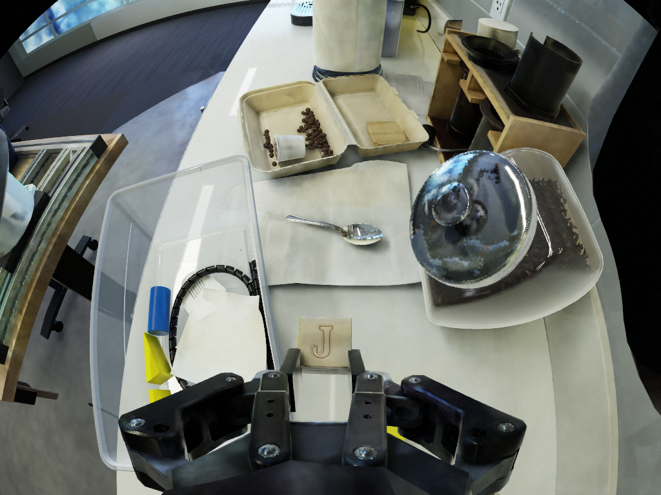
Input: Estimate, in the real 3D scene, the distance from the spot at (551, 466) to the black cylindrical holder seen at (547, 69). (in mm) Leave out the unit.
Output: 482
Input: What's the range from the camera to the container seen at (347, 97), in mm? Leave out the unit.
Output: 570
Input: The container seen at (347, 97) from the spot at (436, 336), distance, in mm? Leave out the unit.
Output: 480
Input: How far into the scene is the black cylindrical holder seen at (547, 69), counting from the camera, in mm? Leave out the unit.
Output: 223
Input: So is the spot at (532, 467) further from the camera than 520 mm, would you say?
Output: no
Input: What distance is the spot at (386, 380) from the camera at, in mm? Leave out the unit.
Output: 129
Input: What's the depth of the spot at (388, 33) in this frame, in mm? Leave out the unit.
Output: 619
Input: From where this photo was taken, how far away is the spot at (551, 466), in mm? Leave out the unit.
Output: 253
